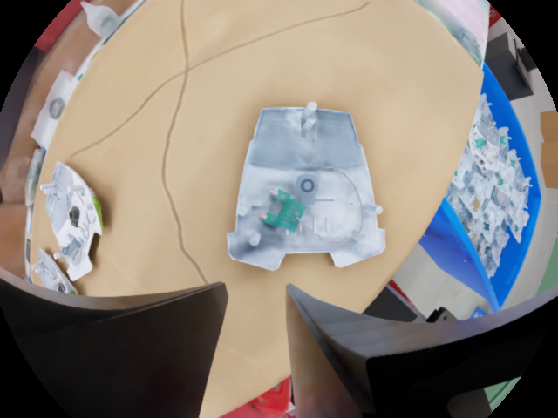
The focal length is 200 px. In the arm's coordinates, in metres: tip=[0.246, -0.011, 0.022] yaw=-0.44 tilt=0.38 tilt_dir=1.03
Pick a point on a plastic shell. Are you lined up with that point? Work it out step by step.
Plastic shell: at (59, 192)
Where the gripper would land: (260, 258)
Offset right in the picture ≈ -0.225 m
Offset up in the picture ≈ 0.051 m
Picture right, in the arm's axes = (cos(yaw), sin(yaw)) = (cos(-0.44), sin(-0.44)) = (0.905, -0.426)
Picture up, in the arm's axes = (-sin(yaw), cos(yaw)) = (0.426, 0.905)
Move = offset right × picture right + offset up × picture up = -0.225 × (0.905, -0.426) + 0.051 × (0.426, 0.905) = (-0.182, 0.142) m
New position = tip + move = (0.246, -0.011) + (-0.182, 0.142) = (0.064, 0.131) m
Distance to move = √((-0.182)² + 0.142²) = 0.231 m
Lined up (within 0.02 m)? 0.231 ≥ 0.02, so no
